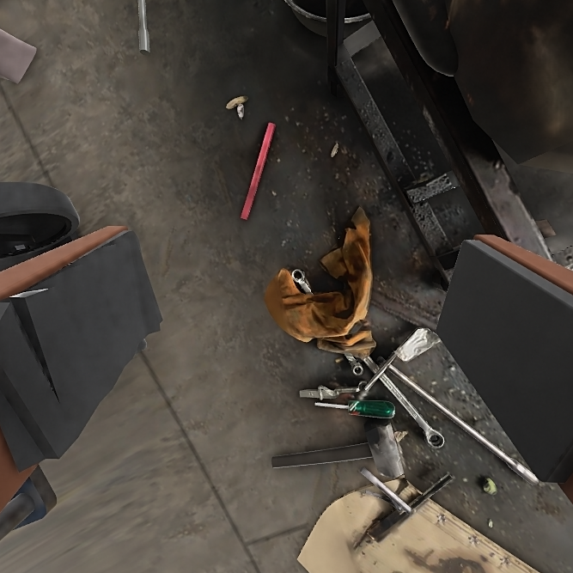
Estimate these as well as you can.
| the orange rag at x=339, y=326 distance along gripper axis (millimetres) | 322 |
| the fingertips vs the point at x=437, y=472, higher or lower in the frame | higher |
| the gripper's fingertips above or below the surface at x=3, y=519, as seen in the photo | above |
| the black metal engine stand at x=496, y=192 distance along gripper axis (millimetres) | 163 |
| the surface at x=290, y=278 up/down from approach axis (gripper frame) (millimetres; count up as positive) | -192 |
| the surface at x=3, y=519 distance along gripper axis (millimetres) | 53 |
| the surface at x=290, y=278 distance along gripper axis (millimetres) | 374 |
